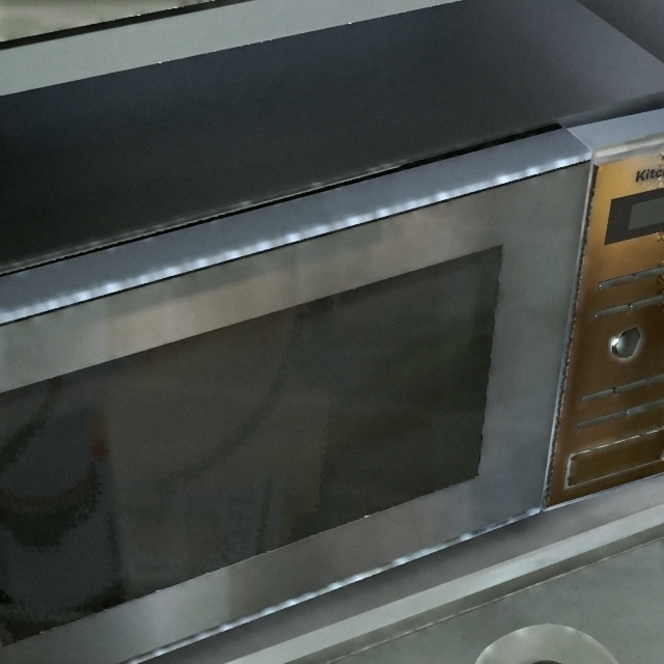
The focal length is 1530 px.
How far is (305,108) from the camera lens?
804 mm

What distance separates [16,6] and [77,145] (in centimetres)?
19.4

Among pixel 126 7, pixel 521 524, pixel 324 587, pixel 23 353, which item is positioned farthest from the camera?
pixel 521 524

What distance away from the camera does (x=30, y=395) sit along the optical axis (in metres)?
0.701

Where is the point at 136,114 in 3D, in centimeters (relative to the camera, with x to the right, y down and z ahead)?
(-10.2, -11.3, 79.5)

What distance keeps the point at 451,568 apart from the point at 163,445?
24.4 cm

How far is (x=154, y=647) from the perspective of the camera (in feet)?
2.762

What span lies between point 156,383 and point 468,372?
0.190 meters

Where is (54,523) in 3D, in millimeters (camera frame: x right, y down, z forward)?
(-137, 94, 754)

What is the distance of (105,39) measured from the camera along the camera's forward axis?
603 mm

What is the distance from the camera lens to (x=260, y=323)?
74.4 cm

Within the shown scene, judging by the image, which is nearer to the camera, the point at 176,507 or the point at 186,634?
the point at 176,507

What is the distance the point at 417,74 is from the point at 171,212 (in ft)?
0.606

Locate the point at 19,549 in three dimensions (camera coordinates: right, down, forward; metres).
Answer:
(-0.154, 0.107, 0.752)

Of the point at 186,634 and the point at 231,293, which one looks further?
the point at 186,634

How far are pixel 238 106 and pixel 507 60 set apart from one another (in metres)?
0.157

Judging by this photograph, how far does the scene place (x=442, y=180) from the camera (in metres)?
0.760

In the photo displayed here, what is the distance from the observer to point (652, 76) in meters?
0.838

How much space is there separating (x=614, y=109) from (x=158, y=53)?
0.298 m

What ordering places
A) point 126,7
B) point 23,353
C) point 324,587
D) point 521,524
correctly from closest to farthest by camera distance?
point 126,7
point 23,353
point 324,587
point 521,524

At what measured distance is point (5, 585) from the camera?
762 millimetres

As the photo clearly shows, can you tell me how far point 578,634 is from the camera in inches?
46.31

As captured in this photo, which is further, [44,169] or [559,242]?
[559,242]
